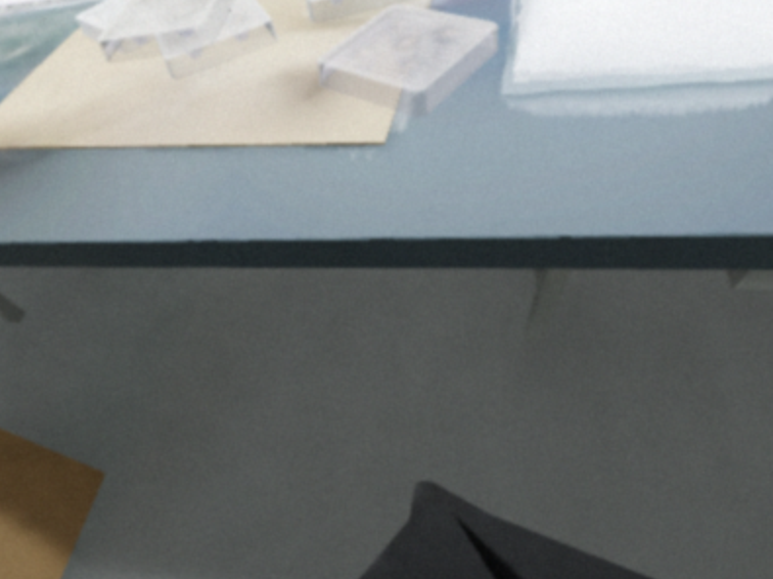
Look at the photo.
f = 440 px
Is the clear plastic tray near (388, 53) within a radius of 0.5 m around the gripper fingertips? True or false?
True
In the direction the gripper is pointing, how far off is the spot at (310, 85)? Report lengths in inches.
Approx. 11.3 in
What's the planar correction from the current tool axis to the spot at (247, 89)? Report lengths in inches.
4.2 in left / 7.2 in up
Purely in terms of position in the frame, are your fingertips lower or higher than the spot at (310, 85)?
Lower
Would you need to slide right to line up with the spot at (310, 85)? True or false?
False
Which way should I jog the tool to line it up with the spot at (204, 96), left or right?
Left
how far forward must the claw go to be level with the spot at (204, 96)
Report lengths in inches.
Approx. 11.9 in
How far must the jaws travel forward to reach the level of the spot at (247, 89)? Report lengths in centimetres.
Approx. 29.9 cm
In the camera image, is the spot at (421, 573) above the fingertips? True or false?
False
